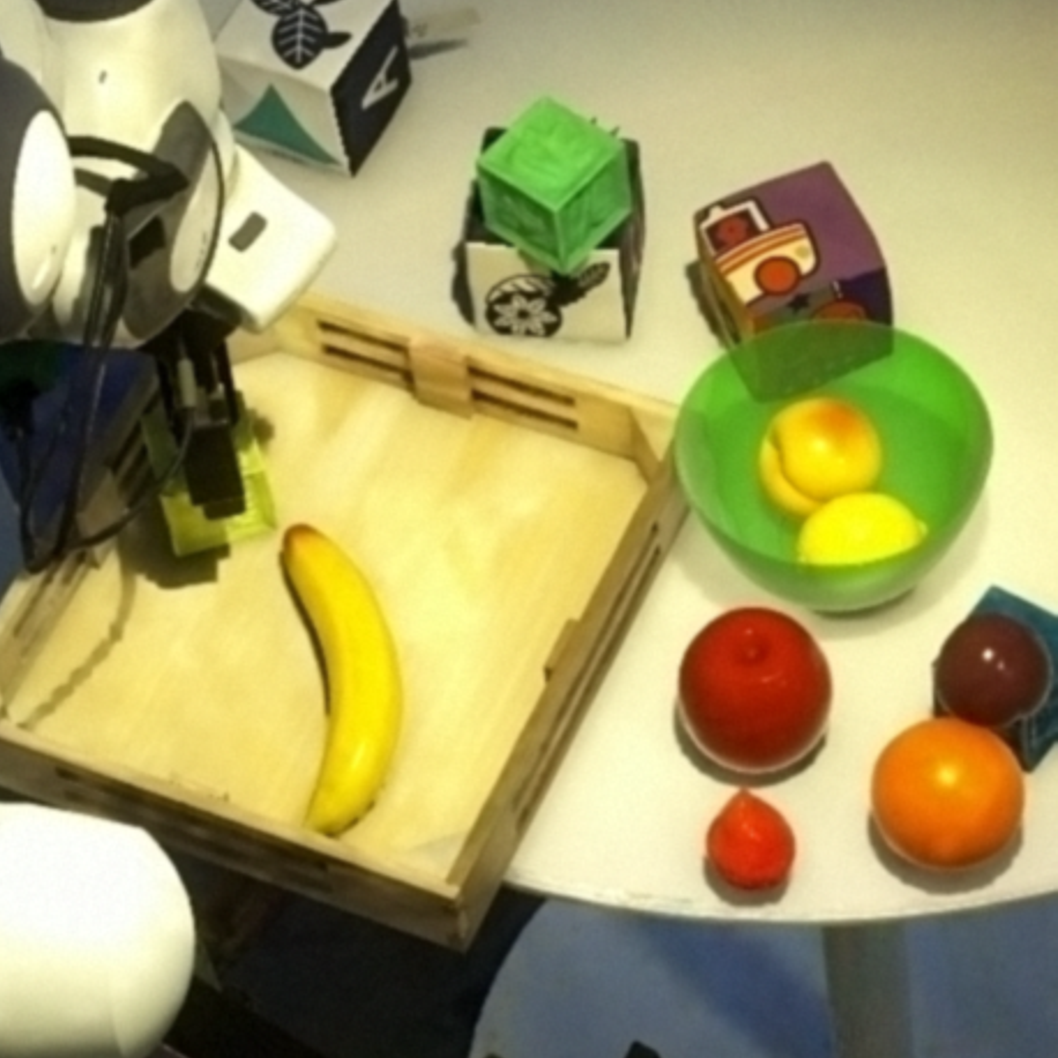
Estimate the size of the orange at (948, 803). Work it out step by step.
Actual size ≈ 7.1 cm
Edge pixels: (948, 716), (948, 870)
Size in pixels = 870 - 716 = 154 px
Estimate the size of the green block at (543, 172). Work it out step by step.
Actual size ≈ 7.5 cm
Edge pixels: (503, 132), (606, 235)
Size in pixels = sqrt((606 - 503)^2 + (235 - 132)^2) = 146 px
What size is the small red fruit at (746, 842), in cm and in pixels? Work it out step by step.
Actual size ≈ 4.3 cm
Edge pixels: (713, 820), (789, 871)
Size in pixels = sqrt((789 - 713)^2 + (871 - 820)^2) = 92 px
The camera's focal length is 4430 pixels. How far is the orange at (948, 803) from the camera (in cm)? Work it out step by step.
Depth = focal length * actual size / size in pixels = 4430 * 7.1 / 154 = 204.2 cm
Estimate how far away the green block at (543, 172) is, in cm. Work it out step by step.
Depth = focal length * actual size / size in pixels = 4430 * 7.5 / 146 = 227.6 cm
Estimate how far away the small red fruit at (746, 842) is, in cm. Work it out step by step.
Depth = focal length * actual size / size in pixels = 4430 * 4.3 / 92 = 207.1 cm
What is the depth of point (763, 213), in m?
2.228
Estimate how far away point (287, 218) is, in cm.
204.0
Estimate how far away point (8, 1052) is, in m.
1.692
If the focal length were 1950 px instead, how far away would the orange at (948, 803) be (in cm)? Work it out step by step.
Depth = focal length * actual size / size in pixels = 1950 * 7.1 / 154 = 89.9 cm
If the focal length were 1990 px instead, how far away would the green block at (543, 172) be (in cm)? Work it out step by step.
Depth = focal length * actual size / size in pixels = 1990 * 7.5 / 146 = 102.2 cm
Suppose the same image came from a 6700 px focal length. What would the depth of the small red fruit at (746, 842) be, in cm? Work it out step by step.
Depth = focal length * actual size / size in pixels = 6700 * 4.3 / 92 = 313.2 cm
